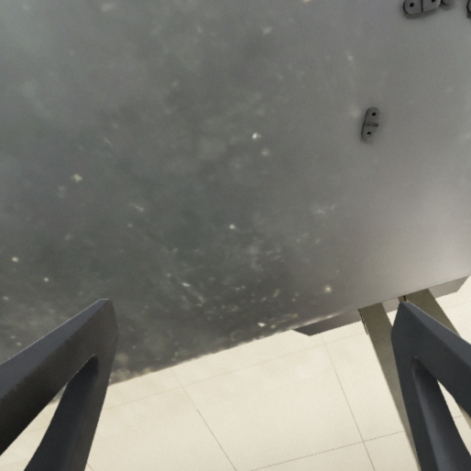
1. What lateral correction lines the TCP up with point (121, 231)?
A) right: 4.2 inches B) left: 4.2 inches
B) left: 4.2 inches
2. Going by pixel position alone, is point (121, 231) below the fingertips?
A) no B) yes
A) no
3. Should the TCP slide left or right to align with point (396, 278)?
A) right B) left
A) right
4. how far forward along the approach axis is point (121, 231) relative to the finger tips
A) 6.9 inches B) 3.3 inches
A) 6.9 inches
